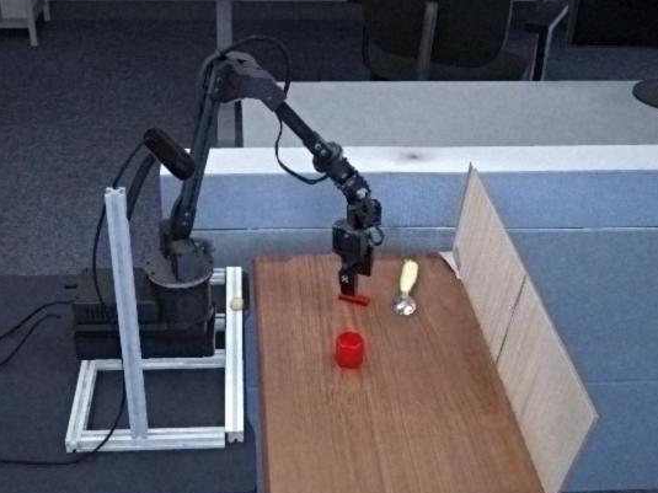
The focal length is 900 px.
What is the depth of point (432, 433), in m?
1.191
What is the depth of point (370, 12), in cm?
277.0
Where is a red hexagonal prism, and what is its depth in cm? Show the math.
Location: (354, 346)
Edge pixels: (348, 368), (351, 331)
Size in the image = √((351 - 348)² + (368 - 331)²) = 37 px
True size ≈ 5.3 cm
Distance from the camera = focal length · true size / size in the image = 900 · 5.3 / 37 = 128.9 cm
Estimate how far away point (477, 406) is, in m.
1.237
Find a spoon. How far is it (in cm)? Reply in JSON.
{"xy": [406, 279], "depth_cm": 147.1}
